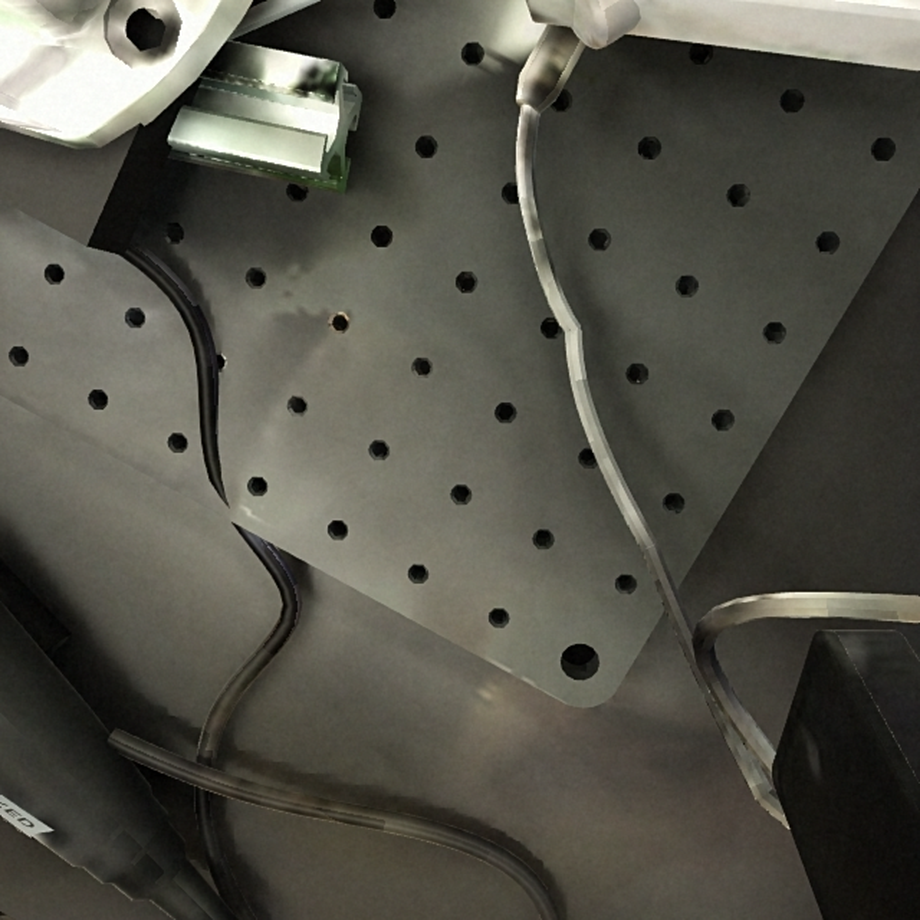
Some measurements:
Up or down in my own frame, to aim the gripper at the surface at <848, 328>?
down
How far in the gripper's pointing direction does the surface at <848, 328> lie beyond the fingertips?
roughly 137 millimetres
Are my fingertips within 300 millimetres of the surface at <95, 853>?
yes
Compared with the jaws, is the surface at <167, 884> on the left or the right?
left
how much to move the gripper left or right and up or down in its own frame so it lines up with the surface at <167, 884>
left: 72 millimetres, then down: 164 millimetres
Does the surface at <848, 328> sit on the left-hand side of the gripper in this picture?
no
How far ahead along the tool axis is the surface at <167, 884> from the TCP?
roughly 68 millimetres
